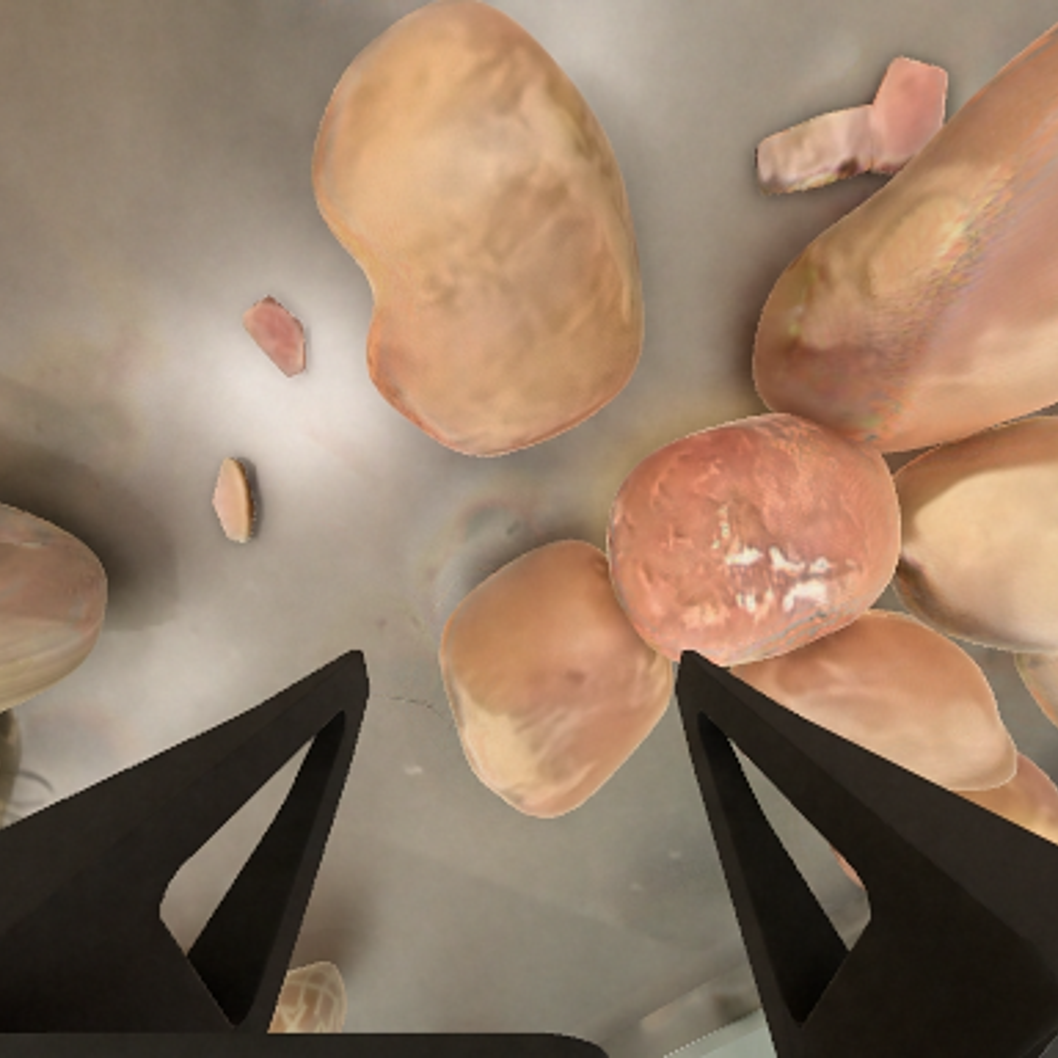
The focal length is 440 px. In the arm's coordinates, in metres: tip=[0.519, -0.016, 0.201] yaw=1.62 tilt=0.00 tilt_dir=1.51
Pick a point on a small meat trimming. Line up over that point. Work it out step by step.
Small meat trimming: at (238, 494)
Spot straight below the gripper: (524, 470)
Gap right in the picture ≈ -0.175 m
Gap up in the picture ≈ -0.011 m
Picture right, in the arm's axes = (cos(yaw), sin(yaw)) = (cos(1.62), sin(1.62)) = (-0.049, 0.999)
Picture up, in the arm's axes = (-sin(yaw), cos(yaw)) = (-0.999, -0.049)
Move = gap right · picture right + gap up · picture up = -0.175 · (-0.049, 0.999) + (-0.011) · (-0.999, -0.049) = (0.020, -0.174) m
New position = tip + move = (0.519, -0.016) + (0.020, -0.174) = (0.539, -0.190) m
Distance to move = √(0.020² + (-0.174)²) = 0.175 m
Lined up already (within 0.02 m)? 0.175 ≥ 0.02, so no
